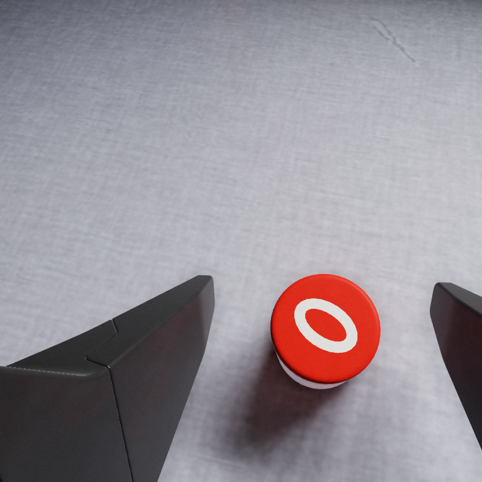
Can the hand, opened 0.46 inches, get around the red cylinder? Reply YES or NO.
NO
